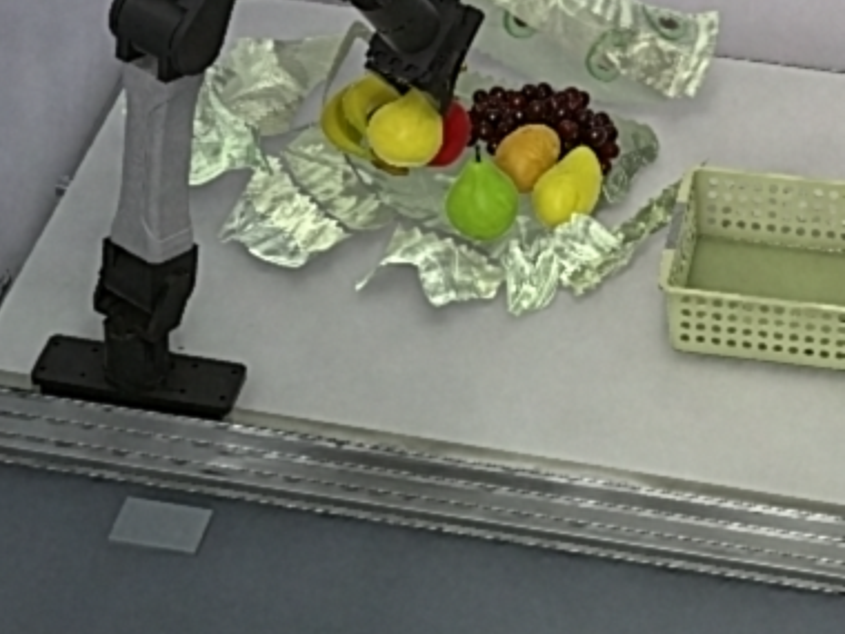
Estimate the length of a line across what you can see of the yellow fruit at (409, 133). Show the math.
Actual size ≈ 7.2 cm
Edge pixels: (382, 106), (433, 157)
Size in pixels = √((433 - 382)² + (157 - 106)²) = 72 px
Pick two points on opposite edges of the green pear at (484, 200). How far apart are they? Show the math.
Actual size ≈ 7.5 cm
Edge pixels: (463, 235), (502, 172)
Size in pixels = √((502 - 463)² + (235 - 172)²) = 74 px
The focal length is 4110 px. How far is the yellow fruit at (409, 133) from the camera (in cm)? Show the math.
Depth = focal length · actual size / size in pixels = 4110 · 7.2 / 72 = 411.0 cm
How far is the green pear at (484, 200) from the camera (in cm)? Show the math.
Depth = focal length · actual size / size in pixels = 4110 · 7.5 / 74 = 416.6 cm
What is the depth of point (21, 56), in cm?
408.4
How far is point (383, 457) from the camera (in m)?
3.830
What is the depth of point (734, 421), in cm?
387.9
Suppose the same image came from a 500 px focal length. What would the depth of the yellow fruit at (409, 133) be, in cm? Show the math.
Depth = focal length · actual size / size in pixels = 500 · 7.2 / 72 = 50.0 cm
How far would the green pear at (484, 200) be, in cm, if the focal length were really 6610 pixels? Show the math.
Depth = focal length · actual size / size in pixels = 6610 · 7.5 / 74 = 669.9 cm
